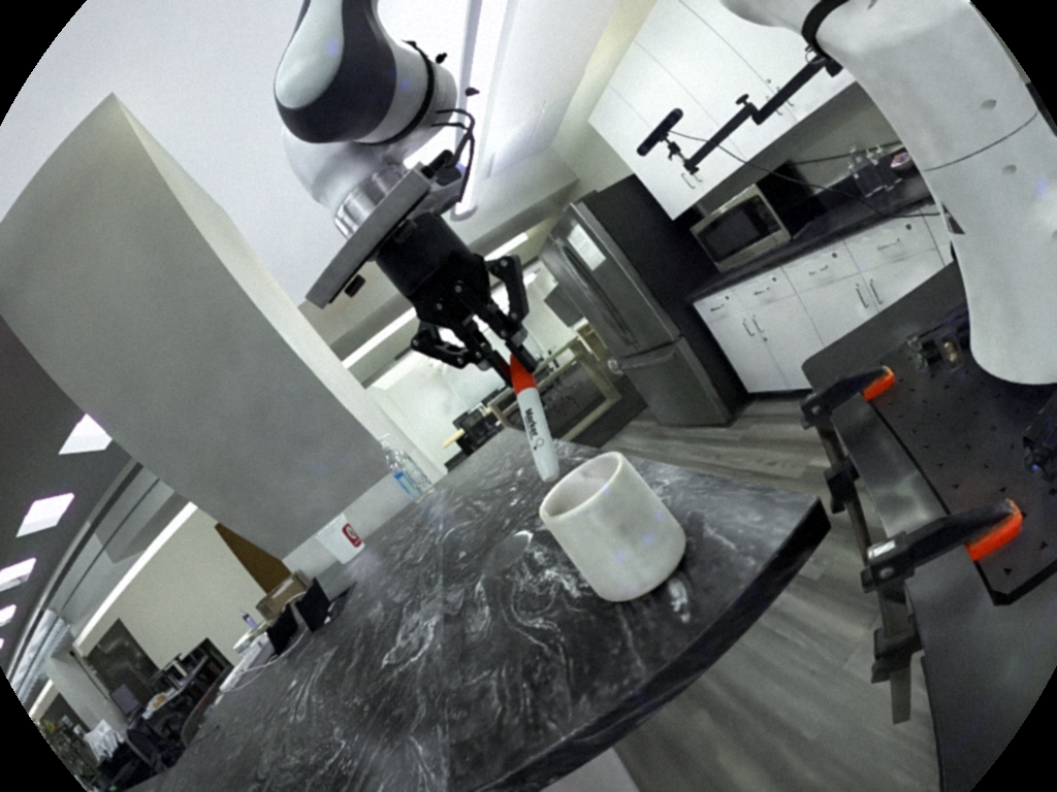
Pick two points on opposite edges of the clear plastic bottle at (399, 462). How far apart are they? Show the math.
True size: about 30.3 cm
Opposite edges: (379, 438), (426, 496)
Size in the image = sqrt((426 - 379)^2 + (496 - 438)^2) = 75 px
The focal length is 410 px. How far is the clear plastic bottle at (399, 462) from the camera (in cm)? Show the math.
Depth = focal length * true size / size in the image = 410 * 30.3 / 75 = 165.6 cm
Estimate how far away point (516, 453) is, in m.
1.200
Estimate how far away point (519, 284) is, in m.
0.344
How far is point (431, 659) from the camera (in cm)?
42.0
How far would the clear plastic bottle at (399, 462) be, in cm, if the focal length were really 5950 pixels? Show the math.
Depth = focal length * true size / size in the image = 5950 * 30.3 / 75 = 2403.8 cm
